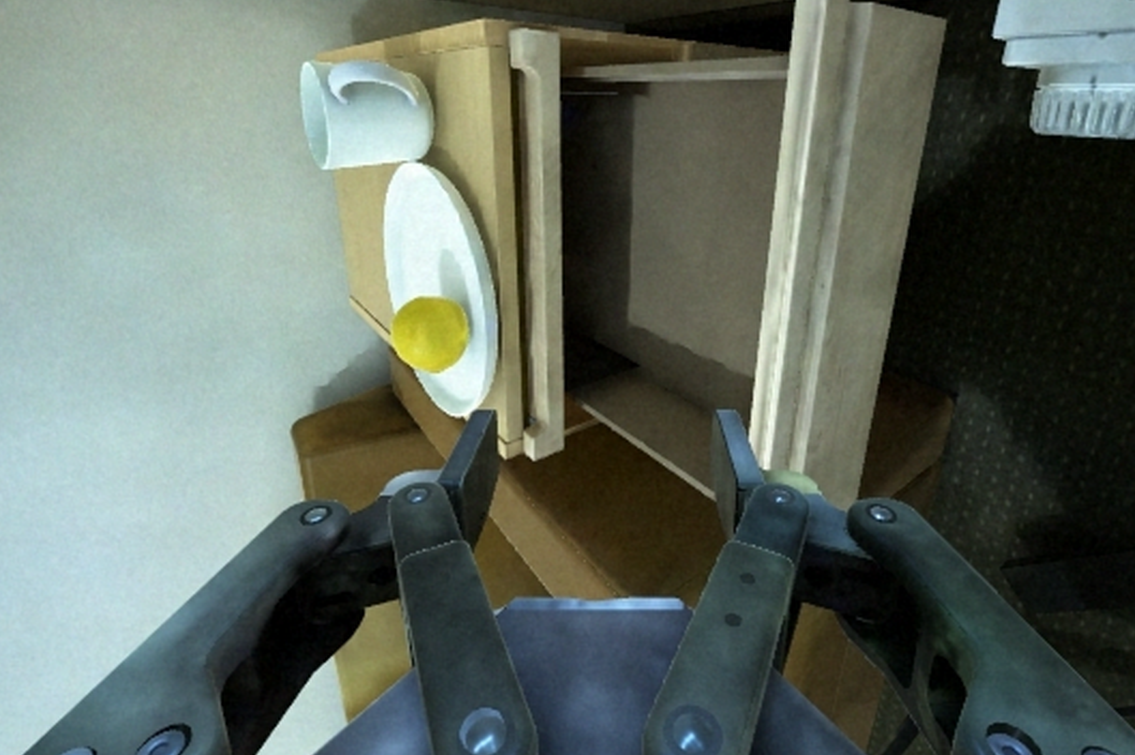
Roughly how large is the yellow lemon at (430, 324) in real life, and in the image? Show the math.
True span ~ 7.2 cm
Edges: (430, 296), (430, 373)
Span in the image = 373 - 296 = 77 px
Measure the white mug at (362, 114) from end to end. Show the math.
True span ~ 12.6 cm
Edges: (303, 114), (432, 114)
Span in the image = 432 - 303 = 129 px
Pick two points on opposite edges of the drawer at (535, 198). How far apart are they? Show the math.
True span ~ 37.9 cm
Edges: (534, 30), (539, 458)
Span in the image = sqrt((539 - 534)**2 + (458 - 30)**2) = 428 px
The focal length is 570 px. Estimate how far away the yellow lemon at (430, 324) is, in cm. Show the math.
Distance = focal length * true span / span in the image = 570 * 7.2 / 77 = 53.3 cm
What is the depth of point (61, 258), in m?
0.76
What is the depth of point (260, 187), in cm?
87.6
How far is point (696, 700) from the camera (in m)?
0.07
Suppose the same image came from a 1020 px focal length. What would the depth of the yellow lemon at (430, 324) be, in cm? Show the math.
Distance = focal length * true span / span in the image = 1020 * 7.2 / 77 = 95.4 cm
